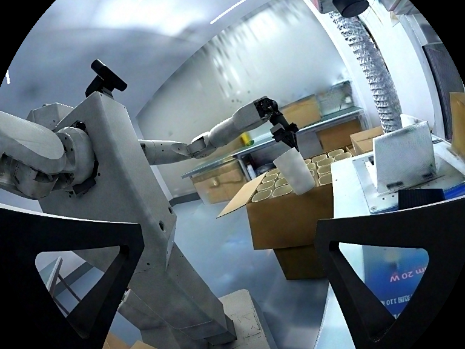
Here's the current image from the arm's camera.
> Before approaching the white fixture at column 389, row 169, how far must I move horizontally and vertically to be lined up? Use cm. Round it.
34 right / 2 up
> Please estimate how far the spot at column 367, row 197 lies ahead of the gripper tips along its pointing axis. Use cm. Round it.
21
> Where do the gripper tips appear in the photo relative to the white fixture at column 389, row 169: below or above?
below
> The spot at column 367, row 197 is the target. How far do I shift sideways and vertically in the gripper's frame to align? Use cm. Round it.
30 right / 4 down
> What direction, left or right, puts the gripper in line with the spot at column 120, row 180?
left
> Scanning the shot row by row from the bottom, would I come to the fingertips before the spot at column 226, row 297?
no
